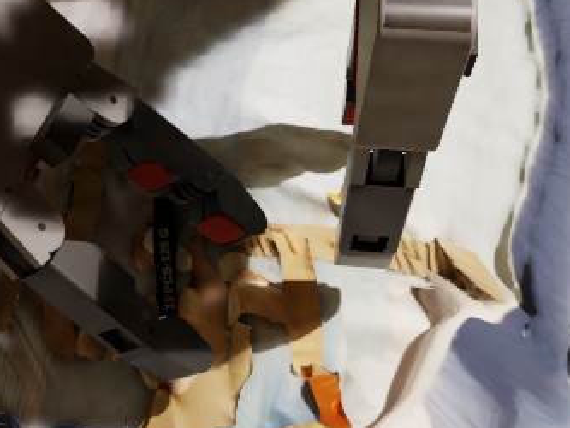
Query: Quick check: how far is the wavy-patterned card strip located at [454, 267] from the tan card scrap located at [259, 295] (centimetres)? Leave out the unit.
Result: 15
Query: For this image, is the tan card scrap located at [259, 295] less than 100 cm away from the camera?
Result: yes
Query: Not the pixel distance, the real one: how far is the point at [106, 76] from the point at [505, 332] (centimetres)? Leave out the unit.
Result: 36
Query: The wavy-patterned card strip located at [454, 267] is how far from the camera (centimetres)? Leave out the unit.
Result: 75
